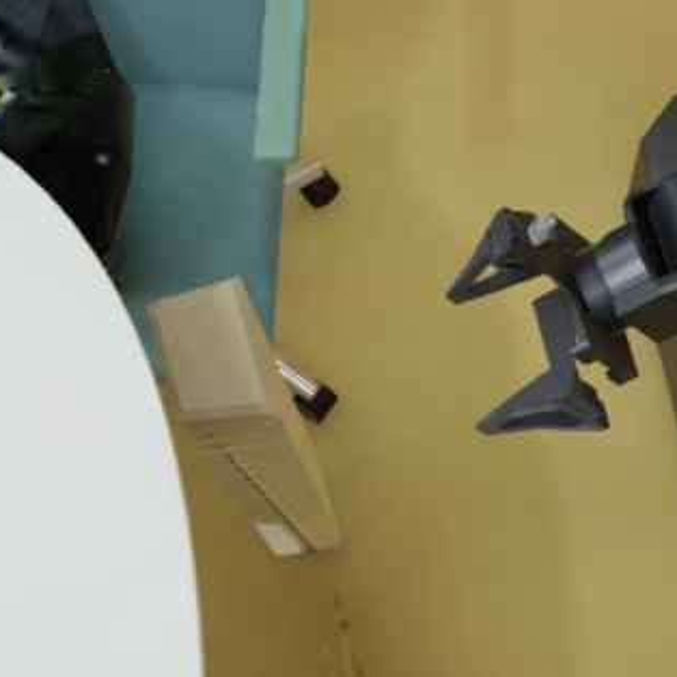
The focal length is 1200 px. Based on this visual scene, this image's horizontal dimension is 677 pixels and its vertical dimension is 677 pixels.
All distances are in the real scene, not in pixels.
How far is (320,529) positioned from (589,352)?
2.927 feet

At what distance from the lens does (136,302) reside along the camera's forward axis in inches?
57.01

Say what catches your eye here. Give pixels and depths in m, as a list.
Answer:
- light tan block (195, 335): 1.155 m

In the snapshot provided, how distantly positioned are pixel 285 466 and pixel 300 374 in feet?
1.309

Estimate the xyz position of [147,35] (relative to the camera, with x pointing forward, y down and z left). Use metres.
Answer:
(1.507, -0.380, 0.239)

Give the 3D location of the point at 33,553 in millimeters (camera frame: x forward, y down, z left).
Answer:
(966, 170, 242)

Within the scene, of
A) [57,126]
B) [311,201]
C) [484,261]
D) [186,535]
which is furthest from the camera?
[311,201]

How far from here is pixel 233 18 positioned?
1.459 m

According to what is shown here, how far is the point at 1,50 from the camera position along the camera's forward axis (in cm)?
131.2

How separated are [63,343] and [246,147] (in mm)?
553

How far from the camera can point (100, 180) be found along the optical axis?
1.381 metres

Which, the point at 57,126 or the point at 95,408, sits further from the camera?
the point at 57,126

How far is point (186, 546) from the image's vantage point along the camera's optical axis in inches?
37.57

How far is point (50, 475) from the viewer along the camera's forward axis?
989 millimetres

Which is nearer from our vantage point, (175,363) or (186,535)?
(186,535)

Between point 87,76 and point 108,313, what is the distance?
46.6cm

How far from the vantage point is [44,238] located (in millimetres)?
1075

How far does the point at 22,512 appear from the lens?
980 mm
